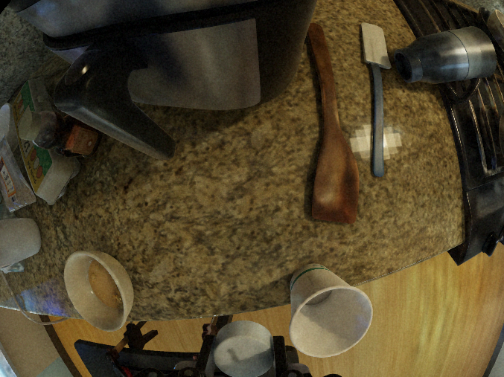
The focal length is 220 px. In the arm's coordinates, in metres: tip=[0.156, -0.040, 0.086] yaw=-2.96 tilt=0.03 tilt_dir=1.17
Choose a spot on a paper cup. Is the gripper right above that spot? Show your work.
Paper cup: at (327, 312)
Where the gripper would land: (253, 268)
Error right in the image ≈ 0.100 m
Error up in the image ≈ -0.055 m
Image right, in the arm's axes = (cos(yaw), sin(yaw)) = (cos(-2.96), sin(-2.96)) = (-0.984, -0.181)
Image up, in the arm's axes = (-sin(yaw), cos(yaw)) = (0.181, -0.984)
Move = error right * image right + error up * image up = 0.100 * (-0.984, -0.181) + (-0.055) * (0.181, -0.984) = (-0.108, 0.036) m
Target = tip + move = (0.156, -0.040) + (-0.108, 0.036) = (0.048, -0.004) m
Length of the move = sqrt((-0.108)^2 + 0.036^2) = 0.114 m
Lined up (within 0.02 m)? 0.114 >= 0.02, so no
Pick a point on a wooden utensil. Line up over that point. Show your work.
Wooden utensil: at (331, 184)
Where the gripper would land: (253, 268)
Error right in the image ≈ 0.102 m
Error up in the image ≈ 0.114 m
Image right, in the arm's axes = (cos(yaw), sin(yaw)) = (cos(-2.96), sin(-2.96)) = (-0.984, -0.181)
Image up, in the arm's axes = (-sin(yaw), cos(yaw)) = (0.181, -0.984)
Move = error right * image right + error up * image up = 0.102 * (-0.984, -0.181) + 0.114 * (0.181, -0.984) = (-0.080, -0.131) m
Target = tip + move = (0.156, -0.040) + (-0.080, -0.131) = (0.076, -0.171) m
Length of the move = sqrt((-0.080)^2 + (-0.131)^2) = 0.153 m
Lined up before moving (within 0.02 m)? 0.153 >= 0.02, so no
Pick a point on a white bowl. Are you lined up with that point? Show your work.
White bowl: at (109, 316)
Where the gripper would land: (253, 268)
Error right in the image ≈ -0.234 m
Error up in the image ≈ -0.091 m
Image right, in the arm's axes = (cos(yaw), sin(yaw)) = (cos(-2.96), sin(-2.96)) = (-0.984, -0.181)
Image up, in the arm's axes = (-sin(yaw), cos(yaw)) = (0.181, -0.984)
Move = error right * image right + error up * image up = -0.234 * (-0.984, -0.181) + (-0.091) * (0.181, -0.984) = (0.214, 0.132) m
Target = tip + move = (0.156, -0.040) + (0.214, 0.132) = (0.370, 0.092) m
Length of the move = sqrt(0.214^2 + 0.132^2) = 0.251 m
Lined up (within 0.02 m)? 0.251 >= 0.02, so no
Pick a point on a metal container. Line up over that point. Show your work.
Metal container: at (441, 53)
Where the gripper would land: (253, 268)
Error right in the image ≈ 0.272 m
Error up in the image ≈ 0.313 m
Image right, in the arm's axes = (cos(yaw), sin(yaw)) = (cos(-2.96), sin(-2.96)) = (-0.984, -0.181)
Image up, in the arm's axes = (-sin(yaw), cos(yaw)) = (0.181, -0.984)
Move = error right * image right + error up * image up = 0.272 * (-0.984, -0.181) + 0.313 * (0.181, -0.984) = (-0.211, -0.357) m
Target = tip + move = (0.156, -0.040) + (-0.211, -0.357) = (-0.055, -0.397) m
Length of the move = sqrt((-0.211)^2 + (-0.357)^2) = 0.415 m
Lined up before moving (within 0.02 m)? 0.415 >= 0.02, so no
